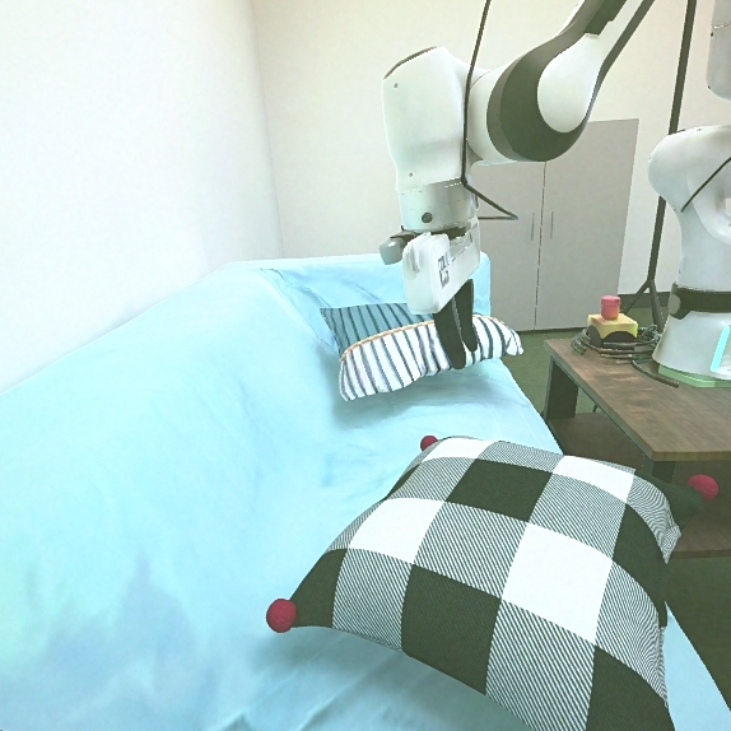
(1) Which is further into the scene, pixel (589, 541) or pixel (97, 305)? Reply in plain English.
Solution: Pixel (97, 305) is more distant.
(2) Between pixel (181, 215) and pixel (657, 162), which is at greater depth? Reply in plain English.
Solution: Farther: pixel (181, 215)
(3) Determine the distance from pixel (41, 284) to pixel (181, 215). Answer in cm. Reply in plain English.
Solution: They're about 74cm apart.
